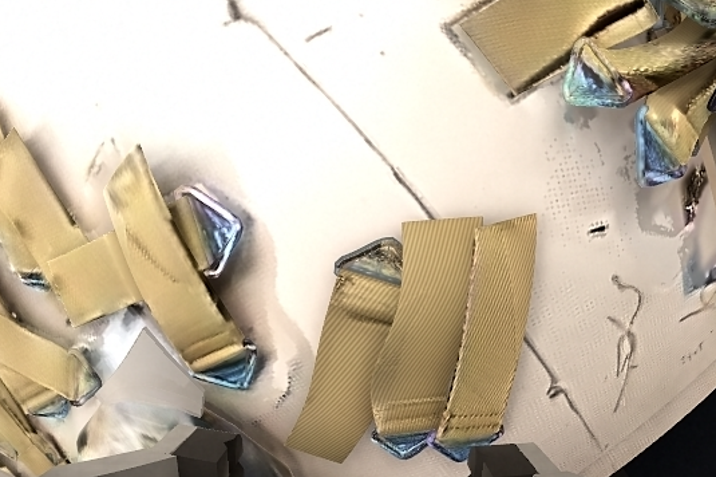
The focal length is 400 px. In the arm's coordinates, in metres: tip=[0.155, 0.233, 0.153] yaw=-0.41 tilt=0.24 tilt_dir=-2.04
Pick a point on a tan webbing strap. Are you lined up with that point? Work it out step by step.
Tan webbing strap: pixel (420, 379)
Spot straight below the gripper: (365, 305)
Offset right in the image ~ 0.029 m
Offset up in the image ~ -0.037 m
Image right, in the arm's axes = (cos(yaw), sin(yaw)) = (cos(-0.41), sin(-0.41)) = (0.917, -0.399)
Image up, in the arm's axes = (-sin(yaw), cos(yaw)) = (0.399, 0.917)
Move = offset right * image right + offset up * image up = 0.029 * (0.917, -0.399) + (-0.037) * (0.399, 0.917) = (0.012, -0.045) m
New position = tip + move = (0.155, 0.233) + (0.012, -0.045) = (0.167, 0.188) m
Distance to move = sqrt(0.012**2 + (-0.045)**2) = 0.047 m
Lined up (within 0.02 m)? 0.047 >= 0.02, so no
